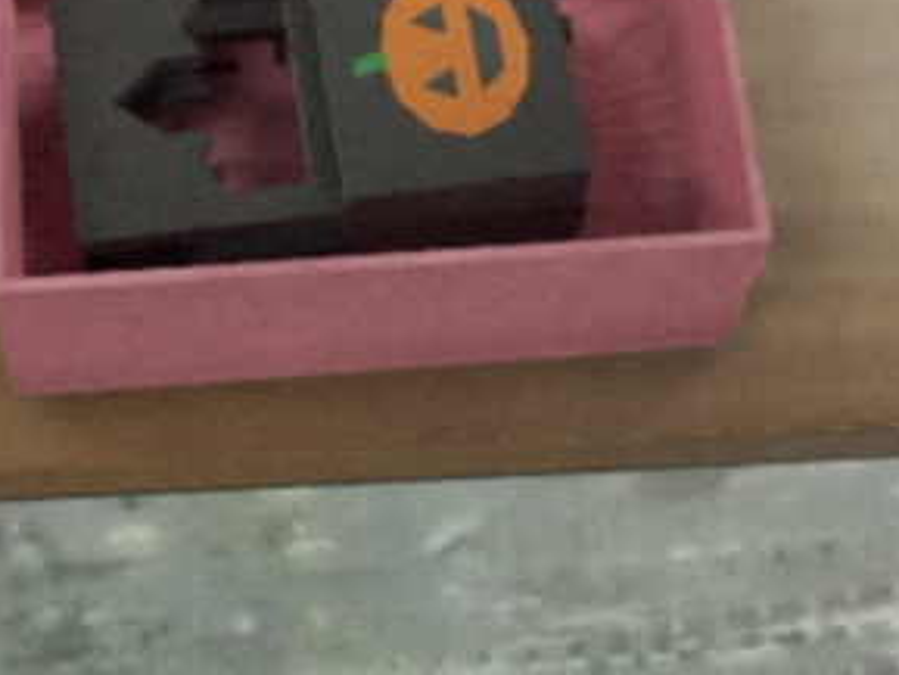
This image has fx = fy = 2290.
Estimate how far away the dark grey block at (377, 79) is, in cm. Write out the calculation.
Actual size ≈ 10.8 cm
Edges: (62, 117), (569, 57)
Size in pixels = sqrt((569 - 62)^2 + (117 - 57)^2) = 511 px
Depth = focal length * actual size / size in pixels = 2290 * 10.8 / 511 = 48.4 cm
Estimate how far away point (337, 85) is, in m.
0.485
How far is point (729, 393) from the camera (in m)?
0.509
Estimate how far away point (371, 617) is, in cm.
140.2
